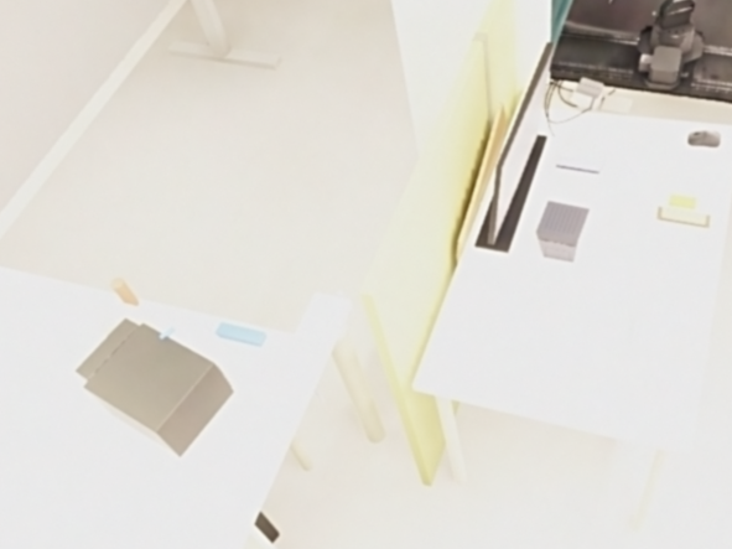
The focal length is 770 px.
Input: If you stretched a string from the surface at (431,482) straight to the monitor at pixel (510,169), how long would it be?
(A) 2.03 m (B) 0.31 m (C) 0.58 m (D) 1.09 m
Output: D
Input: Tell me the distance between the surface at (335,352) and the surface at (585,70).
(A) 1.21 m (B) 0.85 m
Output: A
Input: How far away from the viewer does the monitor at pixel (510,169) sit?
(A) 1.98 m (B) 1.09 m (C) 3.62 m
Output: A
